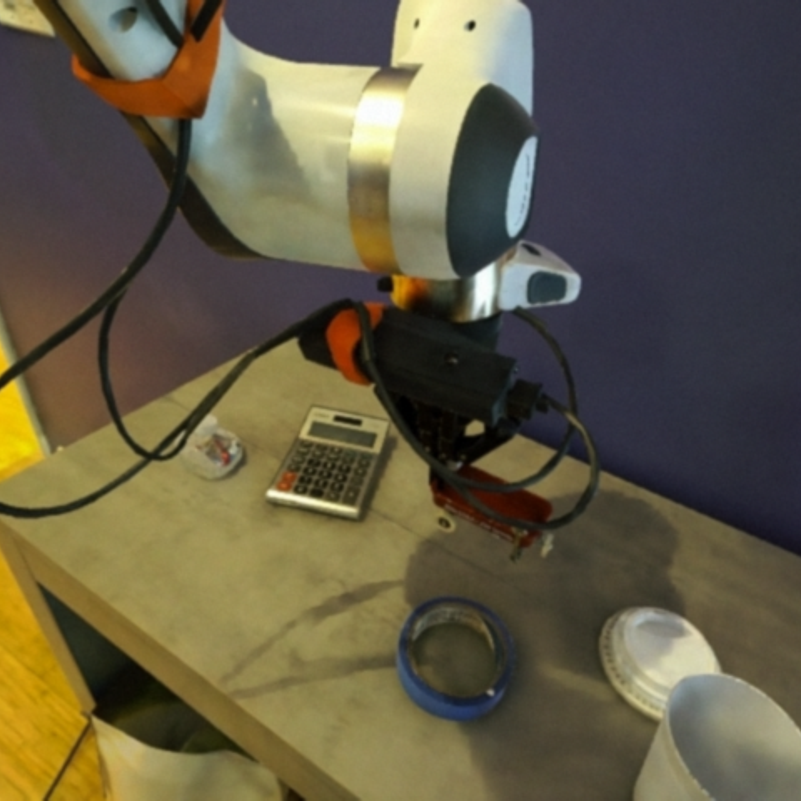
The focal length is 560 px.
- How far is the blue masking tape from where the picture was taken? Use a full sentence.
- The scene depth at the blue masking tape is 48.3cm.
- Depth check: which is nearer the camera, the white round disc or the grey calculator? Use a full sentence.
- Of the grey calculator and the white round disc, the one nearer the lens is the white round disc.
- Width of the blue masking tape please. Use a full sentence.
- Edge to edge, the blue masking tape spans 9.4cm.
